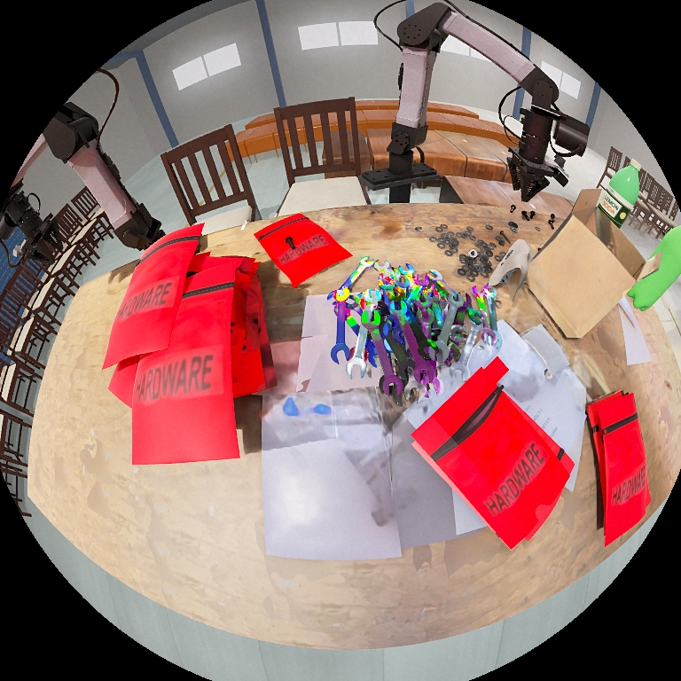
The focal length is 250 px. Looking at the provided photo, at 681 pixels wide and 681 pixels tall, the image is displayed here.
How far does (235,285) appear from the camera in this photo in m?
0.337

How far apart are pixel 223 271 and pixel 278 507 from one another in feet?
0.872

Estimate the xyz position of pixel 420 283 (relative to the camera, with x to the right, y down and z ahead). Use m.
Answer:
(0.117, -0.084, 0.348)

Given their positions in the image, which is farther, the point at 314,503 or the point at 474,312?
the point at 474,312

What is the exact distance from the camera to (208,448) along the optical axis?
15.1 cm

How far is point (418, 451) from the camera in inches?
9.95

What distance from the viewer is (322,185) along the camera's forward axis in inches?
41.94

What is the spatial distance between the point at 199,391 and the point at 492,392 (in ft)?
0.976

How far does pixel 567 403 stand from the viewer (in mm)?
247

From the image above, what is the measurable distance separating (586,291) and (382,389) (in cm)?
37.4

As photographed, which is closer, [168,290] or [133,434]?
[133,434]

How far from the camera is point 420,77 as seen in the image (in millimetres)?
280

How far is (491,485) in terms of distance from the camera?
0.199 meters

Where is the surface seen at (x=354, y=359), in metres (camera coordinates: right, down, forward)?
(0.017, 0.023, 0.307)

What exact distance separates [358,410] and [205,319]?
0.190 metres

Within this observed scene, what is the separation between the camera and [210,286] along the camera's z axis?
0.229m

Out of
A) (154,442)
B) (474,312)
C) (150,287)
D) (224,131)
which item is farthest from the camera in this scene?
(224,131)
